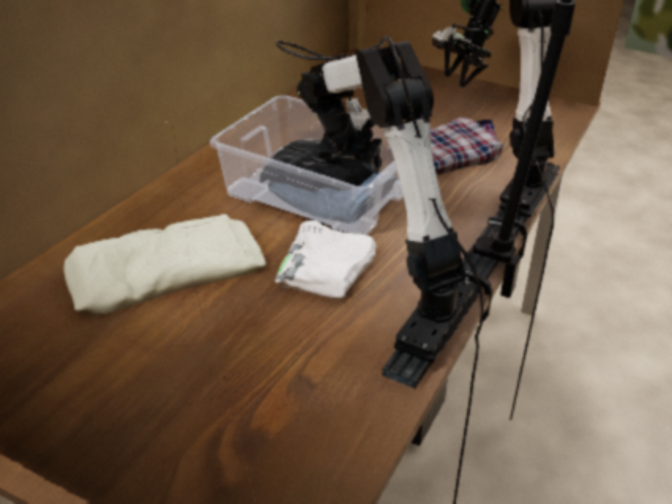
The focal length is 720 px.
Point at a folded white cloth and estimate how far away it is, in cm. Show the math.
Position in the image: (332, 265)
Endpoints: (288, 250), (362, 272)
Size in pixels = sqrt((362 - 288)^2 + (272 - 250)^2) = 77 px
Real size ≈ 14.9 cm
Distance from the camera = focal length * real size / size in pixels = 720 * 14.9 / 77 = 139.3 cm
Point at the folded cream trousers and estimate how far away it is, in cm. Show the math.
Position in the image: (212, 248)
Endpoints: (67, 286), (253, 238)
Size in pixels = sqrt((253 - 67)^2 + (286 - 238)^2) = 192 px
Real size ≈ 34.6 cm
Distance from the camera = focal length * real size / size in pixels = 720 * 34.6 / 192 = 129.8 cm
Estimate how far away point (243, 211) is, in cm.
156.3
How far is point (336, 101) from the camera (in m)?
1.39
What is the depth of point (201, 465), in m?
1.05
